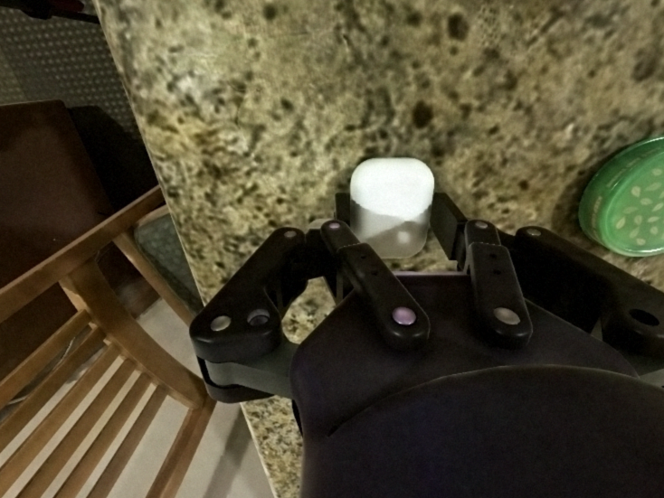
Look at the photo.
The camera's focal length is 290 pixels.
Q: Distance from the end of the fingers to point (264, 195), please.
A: 7.3 centimeters
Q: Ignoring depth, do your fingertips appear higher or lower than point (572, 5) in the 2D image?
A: lower
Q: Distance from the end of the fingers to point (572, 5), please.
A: 12.5 centimeters
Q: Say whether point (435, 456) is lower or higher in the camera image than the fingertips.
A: lower
